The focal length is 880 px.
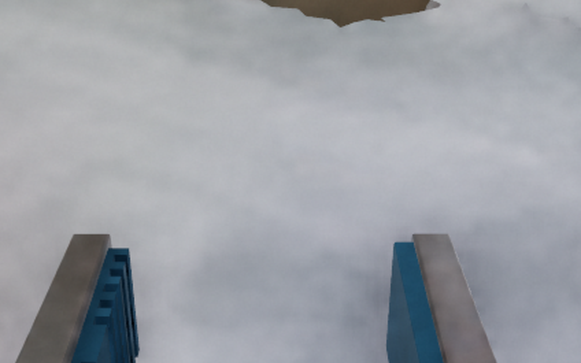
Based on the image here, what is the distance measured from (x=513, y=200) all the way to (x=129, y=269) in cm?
7.2

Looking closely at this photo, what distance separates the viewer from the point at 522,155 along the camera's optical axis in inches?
6.57

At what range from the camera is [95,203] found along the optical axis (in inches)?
6.72

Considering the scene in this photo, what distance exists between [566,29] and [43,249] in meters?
0.118

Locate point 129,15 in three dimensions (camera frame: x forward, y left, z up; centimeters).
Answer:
(18.7, 3.4, 3.5)

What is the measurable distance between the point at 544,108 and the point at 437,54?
0.025 metres

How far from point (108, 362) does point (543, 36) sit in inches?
4.64

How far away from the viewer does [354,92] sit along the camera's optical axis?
17.5 centimetres

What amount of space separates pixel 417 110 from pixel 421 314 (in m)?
0.061

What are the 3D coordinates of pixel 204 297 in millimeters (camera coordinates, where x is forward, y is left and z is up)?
(167, 16, -22)

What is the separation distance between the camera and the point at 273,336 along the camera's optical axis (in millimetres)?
165

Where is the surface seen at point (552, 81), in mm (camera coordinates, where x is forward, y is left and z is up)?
(178, -53, 20)

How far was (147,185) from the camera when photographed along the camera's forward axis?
170 millimetres

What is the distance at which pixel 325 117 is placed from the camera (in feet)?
0.564

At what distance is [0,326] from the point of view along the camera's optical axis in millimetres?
170

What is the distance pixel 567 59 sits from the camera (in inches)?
7.26

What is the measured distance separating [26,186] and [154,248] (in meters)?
0.028

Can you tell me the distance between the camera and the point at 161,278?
168 millimetres
